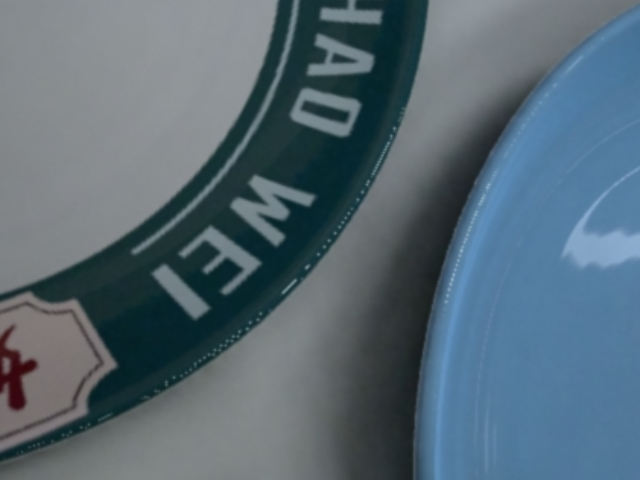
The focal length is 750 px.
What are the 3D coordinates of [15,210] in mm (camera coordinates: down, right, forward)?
(-5, -47, 118)

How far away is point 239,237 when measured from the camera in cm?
12.3

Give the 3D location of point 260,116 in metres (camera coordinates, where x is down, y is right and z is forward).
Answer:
(-0.022, -0.010, 0.131)

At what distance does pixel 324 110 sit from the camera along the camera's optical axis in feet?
0.43

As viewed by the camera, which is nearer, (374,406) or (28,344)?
(28,344)

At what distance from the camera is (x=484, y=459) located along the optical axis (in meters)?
0.14

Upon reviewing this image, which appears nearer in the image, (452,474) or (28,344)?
(28,344)

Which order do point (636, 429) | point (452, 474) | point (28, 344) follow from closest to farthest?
point (28, 344)
point (452, 474)
point (636, 429)

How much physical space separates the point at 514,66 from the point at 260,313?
0.283 ft

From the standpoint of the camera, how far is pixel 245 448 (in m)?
0.13

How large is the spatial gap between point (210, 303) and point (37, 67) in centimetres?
4.7

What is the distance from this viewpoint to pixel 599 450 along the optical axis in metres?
0.15

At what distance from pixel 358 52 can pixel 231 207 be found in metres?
0.04

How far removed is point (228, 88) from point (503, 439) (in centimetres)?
8.3

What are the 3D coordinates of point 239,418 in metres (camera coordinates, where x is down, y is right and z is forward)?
(0.031, -0.014, 0.131)

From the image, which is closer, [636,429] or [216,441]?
[216,441]

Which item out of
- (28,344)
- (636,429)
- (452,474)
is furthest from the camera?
(636,429)

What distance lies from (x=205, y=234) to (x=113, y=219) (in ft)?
0.05

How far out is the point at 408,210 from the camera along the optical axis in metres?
0.15

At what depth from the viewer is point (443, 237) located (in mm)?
151

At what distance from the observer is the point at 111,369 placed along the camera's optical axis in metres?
0.11

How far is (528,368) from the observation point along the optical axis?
0.15m

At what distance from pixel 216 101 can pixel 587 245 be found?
82 mm
